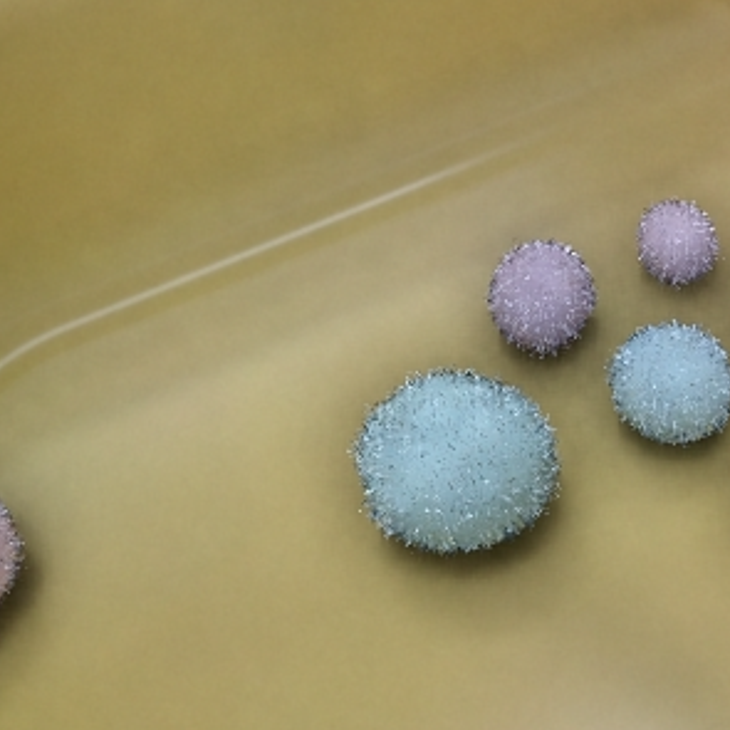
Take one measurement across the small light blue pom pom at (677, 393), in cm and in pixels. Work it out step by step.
Actual span: about 1.8 cm
Edges: (652, 324), (695, 441)
Span in the image = sqrt((695 - 652)^2 + (441 - 324)^2) = 125 px
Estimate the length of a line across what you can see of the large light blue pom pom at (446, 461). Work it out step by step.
Actual span: about 2.9 cm
Edges: (363, 485), (551, 433)
Span in the image = sqrt((551 - 363)^2 + (485 - 433)^2) = 195 px
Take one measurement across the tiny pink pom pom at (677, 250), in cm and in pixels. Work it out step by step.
Actual span: about 1.4 cm
Edges: (668, 198), (682, 279)
Span in the image = sqrt((682 - 668)^2 + (279 - 198)^2) = 82 px
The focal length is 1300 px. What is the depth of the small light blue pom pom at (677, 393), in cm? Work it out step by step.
Distance = focal length * actual span / span in the image = 1300 * 1.8 / 125 = 18.7 cm
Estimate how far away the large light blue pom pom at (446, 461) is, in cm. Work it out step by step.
Distance = focal length * actual span / span in the image = 1300 * 2.9 / 195 = 19.3 cm
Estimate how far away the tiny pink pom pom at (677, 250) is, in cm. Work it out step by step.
Distance = focal length * actual span / span in the image = 1300 * 1.4 / 82 = 22.2 cm
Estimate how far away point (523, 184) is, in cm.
23.1
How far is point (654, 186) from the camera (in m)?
0.23
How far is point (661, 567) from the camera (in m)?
0.19
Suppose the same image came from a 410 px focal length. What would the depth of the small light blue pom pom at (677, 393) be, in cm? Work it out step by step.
Distance = focal length * actual span / span in the image = 410 * 1.8 / 125 = 5.9 cm
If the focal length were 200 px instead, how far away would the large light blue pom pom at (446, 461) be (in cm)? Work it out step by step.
Distance = focal length * actual span / span in the image = 200 * 2.9 / 195 = 3.0 cm
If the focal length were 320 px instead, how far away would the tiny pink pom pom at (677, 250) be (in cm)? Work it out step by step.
Distance = focal length * actual span / span in the image = 320 * 1.4 / 82 = 5.5 cm
